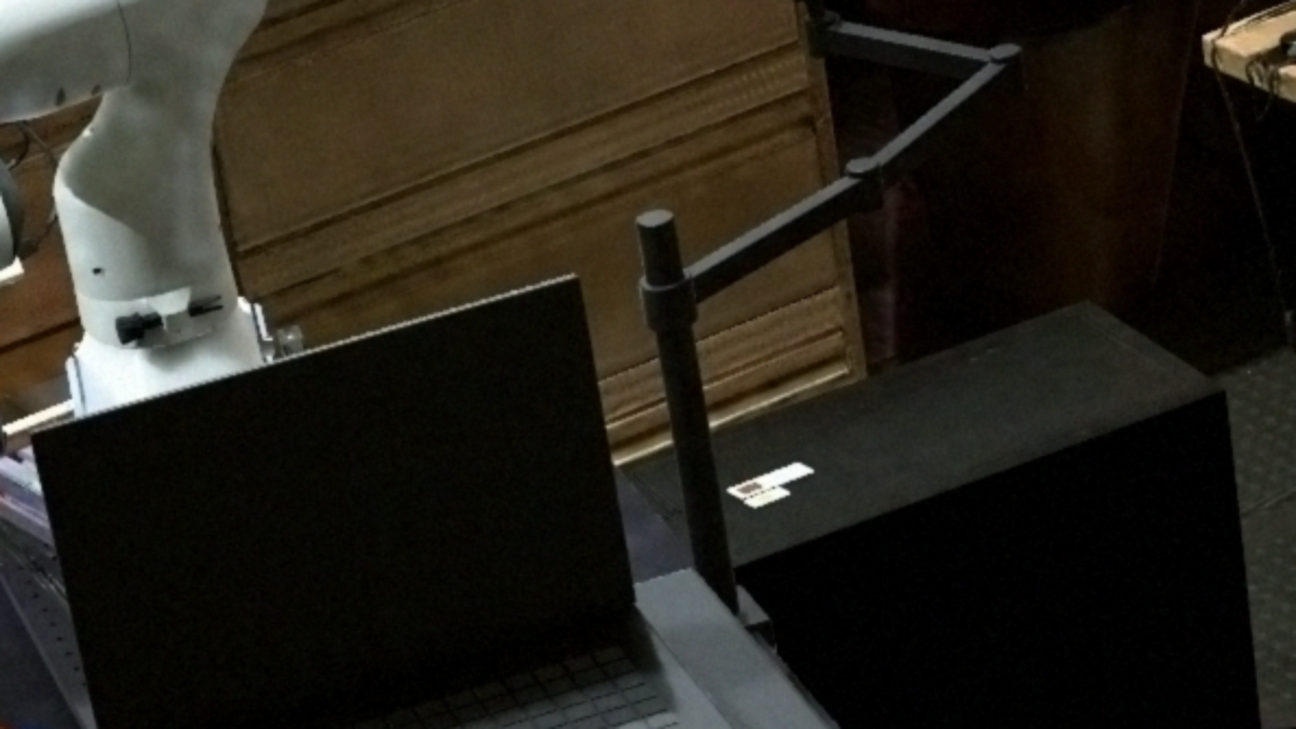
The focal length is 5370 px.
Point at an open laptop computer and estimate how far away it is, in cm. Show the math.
Position in the image: (382, 649)
Opposite edges: (91, 707), (625, 541)
Size in pixels = √((625 - 91)² + (707 - 541)²) = 559 px
Physical size ≈ 35.9 cm
Depth = focal length × physical size / size in pixels = 5370 × 35.9 / 559 = 344.9 cm
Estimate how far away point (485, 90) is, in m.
4.947
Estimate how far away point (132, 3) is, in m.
3.675
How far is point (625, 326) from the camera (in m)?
5.107
